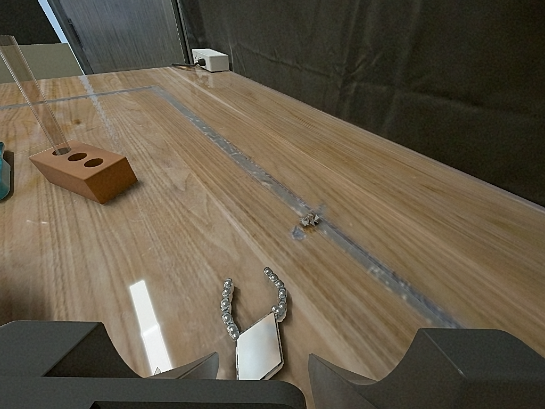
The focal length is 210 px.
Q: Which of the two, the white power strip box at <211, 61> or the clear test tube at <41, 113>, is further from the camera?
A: the white power strip box
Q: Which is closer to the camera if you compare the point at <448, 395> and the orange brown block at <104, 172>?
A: the point at <448, 395>
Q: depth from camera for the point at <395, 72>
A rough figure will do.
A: 0.36 metres
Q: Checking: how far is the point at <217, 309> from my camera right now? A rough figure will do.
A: 0.17 metres
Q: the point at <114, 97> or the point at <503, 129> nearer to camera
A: the point at <503, 129>
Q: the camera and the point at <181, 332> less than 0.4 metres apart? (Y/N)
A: Y
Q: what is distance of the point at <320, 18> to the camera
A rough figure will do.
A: 0.42 metres
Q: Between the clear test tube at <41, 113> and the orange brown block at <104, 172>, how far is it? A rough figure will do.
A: 0.09 metres
